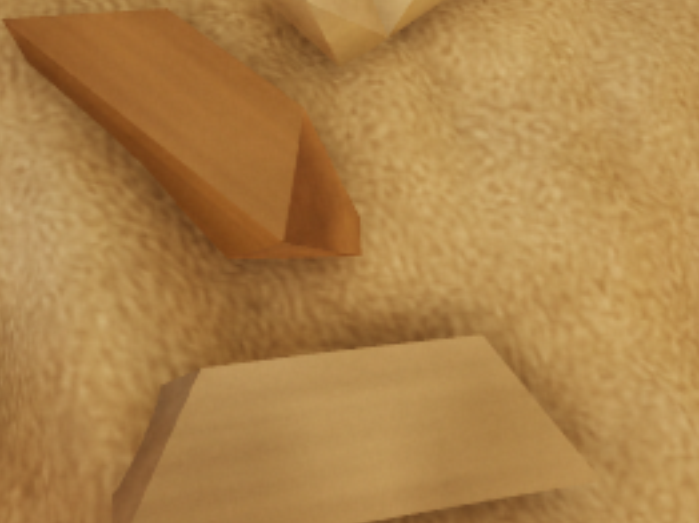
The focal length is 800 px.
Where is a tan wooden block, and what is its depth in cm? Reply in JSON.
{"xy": [302, 412], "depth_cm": 9.6}
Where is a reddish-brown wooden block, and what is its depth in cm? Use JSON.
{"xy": [156, 78], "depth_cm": 12.4}
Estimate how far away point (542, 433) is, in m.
0.10
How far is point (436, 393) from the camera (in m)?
0.10
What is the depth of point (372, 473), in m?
0.10
